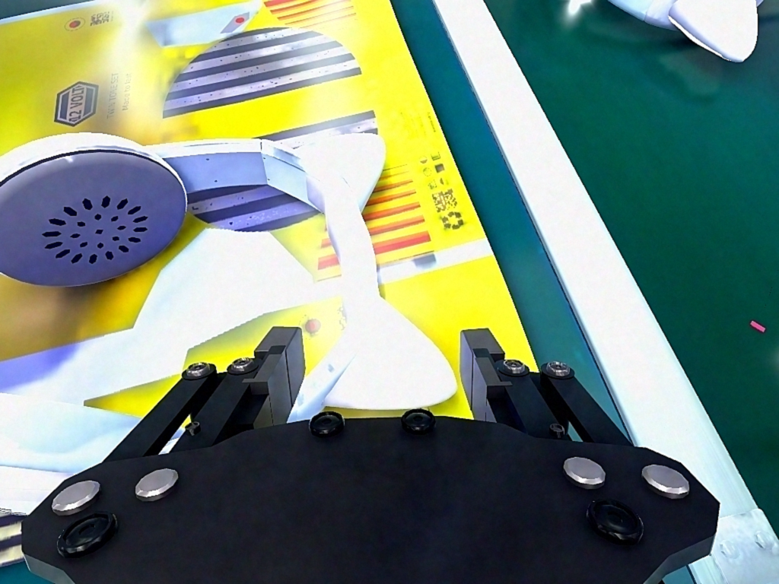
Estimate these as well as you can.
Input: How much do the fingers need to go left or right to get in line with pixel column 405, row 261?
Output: 1.2 cm right
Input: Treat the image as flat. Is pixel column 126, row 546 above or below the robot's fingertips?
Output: below
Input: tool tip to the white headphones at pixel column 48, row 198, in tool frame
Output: 15.5 cm left / 4.0 cm up / 7.9 cm forward
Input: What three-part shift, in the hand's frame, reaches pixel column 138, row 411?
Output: 13.1 cm left / 7.1 cm down / 7.6 cm forward
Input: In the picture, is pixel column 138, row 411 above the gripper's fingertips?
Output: no
